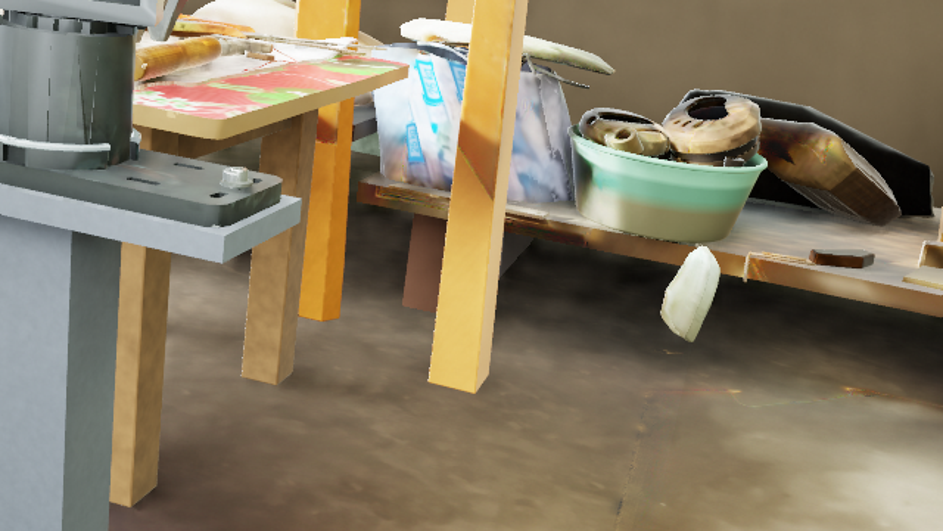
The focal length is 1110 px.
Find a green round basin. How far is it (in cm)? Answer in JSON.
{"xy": [613, 191], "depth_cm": 122.1}
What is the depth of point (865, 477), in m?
1.099
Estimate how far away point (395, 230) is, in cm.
172.0
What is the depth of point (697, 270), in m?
1.179
